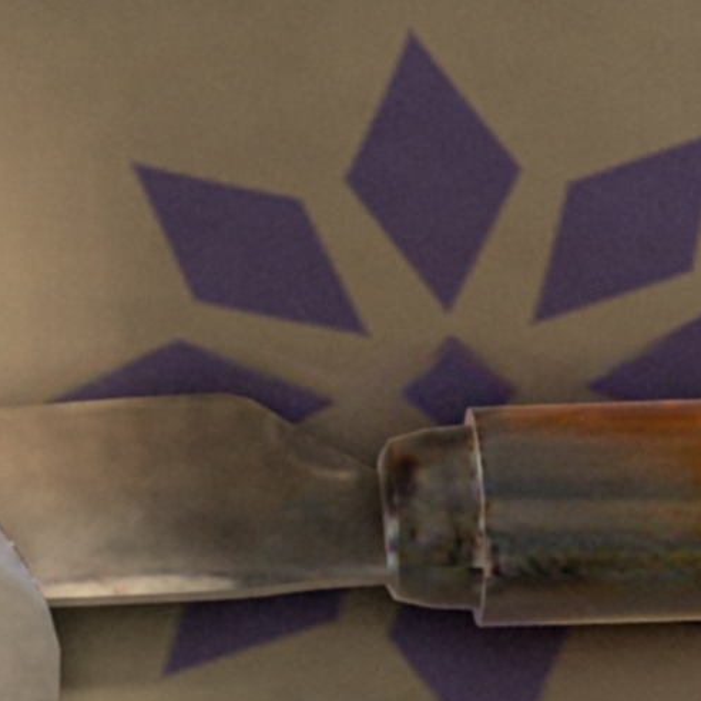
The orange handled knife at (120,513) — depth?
Maybe 559 mm.
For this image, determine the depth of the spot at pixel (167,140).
The spot at pixel (167,140) sits about 600 mm away.
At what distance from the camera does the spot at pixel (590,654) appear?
The depth is 565 mm.
